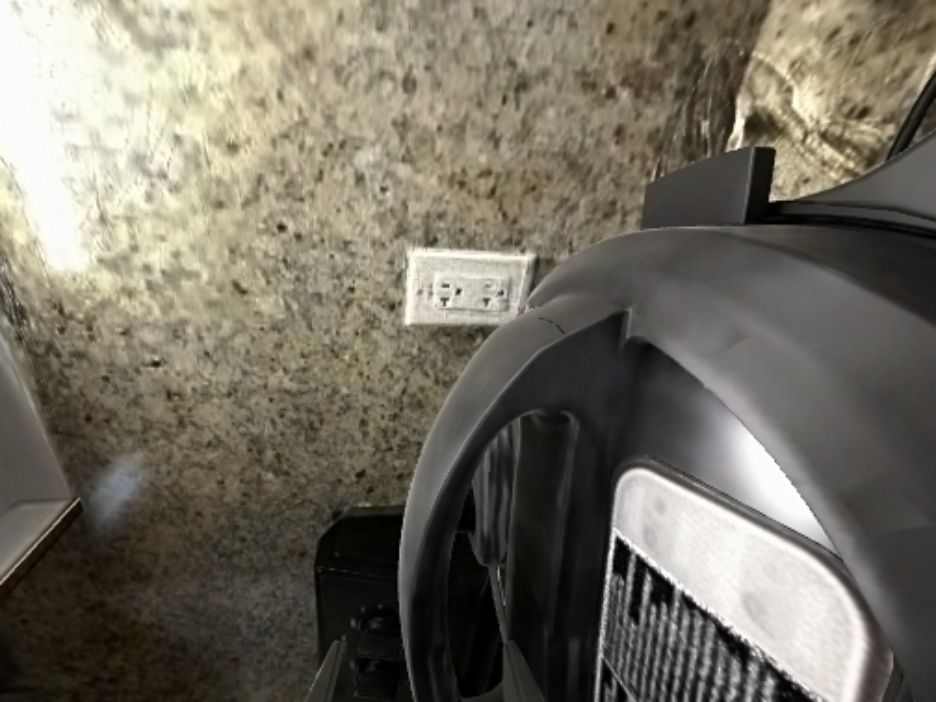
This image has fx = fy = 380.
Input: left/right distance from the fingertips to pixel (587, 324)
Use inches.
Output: 1.6 inches to the right.
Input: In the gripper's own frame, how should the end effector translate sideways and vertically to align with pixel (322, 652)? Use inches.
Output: 4.3 inches to the left, 10.8 inches down.
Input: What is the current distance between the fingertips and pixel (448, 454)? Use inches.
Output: Roughly 1.9 inches.
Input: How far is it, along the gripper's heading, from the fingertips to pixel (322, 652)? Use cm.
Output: 29.2 centimeters.
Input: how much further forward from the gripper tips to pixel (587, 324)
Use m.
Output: 0.009 meters forward.
